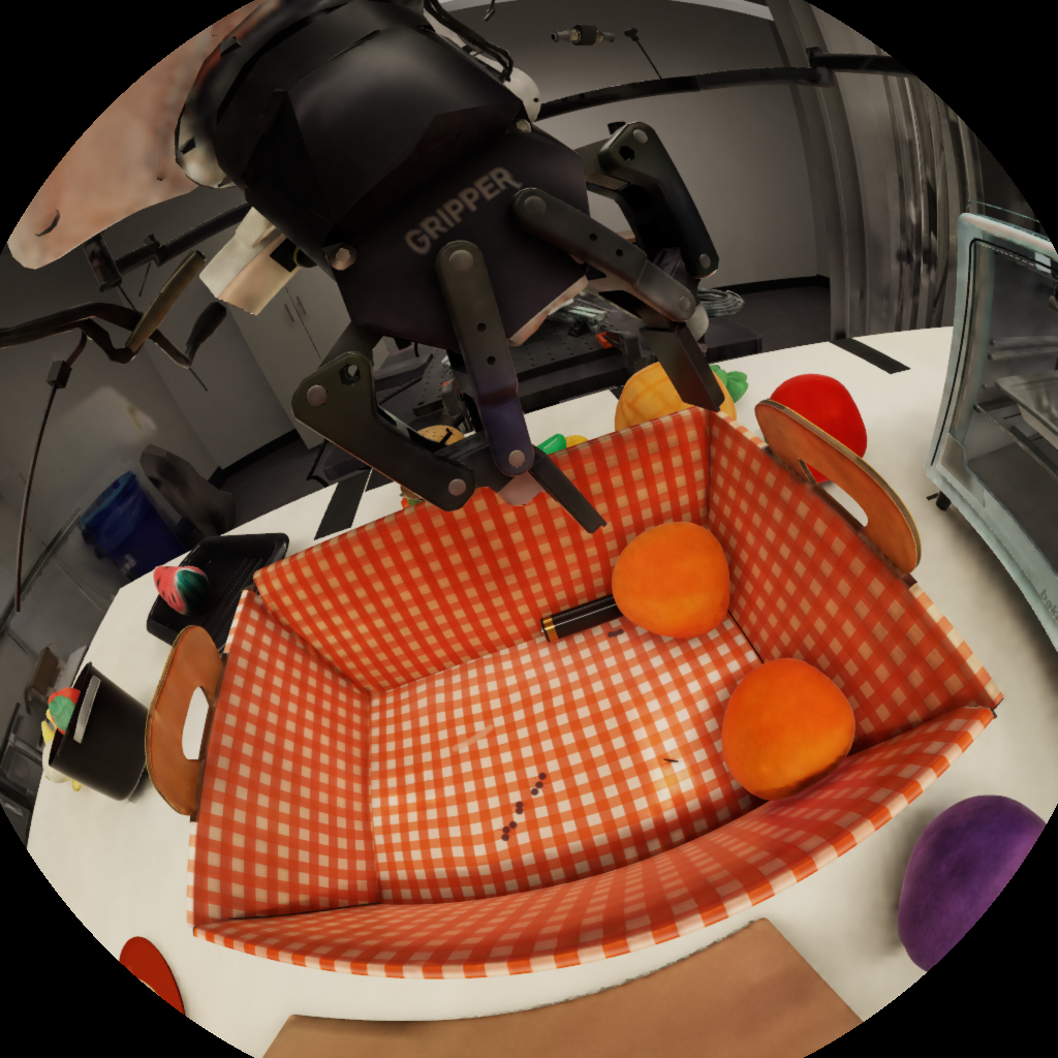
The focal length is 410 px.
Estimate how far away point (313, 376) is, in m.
0.088
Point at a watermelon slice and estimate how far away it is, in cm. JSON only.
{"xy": [192, 589], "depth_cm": 31.7}
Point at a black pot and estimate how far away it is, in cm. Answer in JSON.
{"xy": [105, 715], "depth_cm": 18.3}
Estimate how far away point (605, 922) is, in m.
0.062
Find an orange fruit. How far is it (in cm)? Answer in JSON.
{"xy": [668, 560], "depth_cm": 16.9}
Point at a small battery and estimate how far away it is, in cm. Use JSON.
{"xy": [553, 623], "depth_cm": 20.9}
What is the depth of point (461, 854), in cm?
14.3
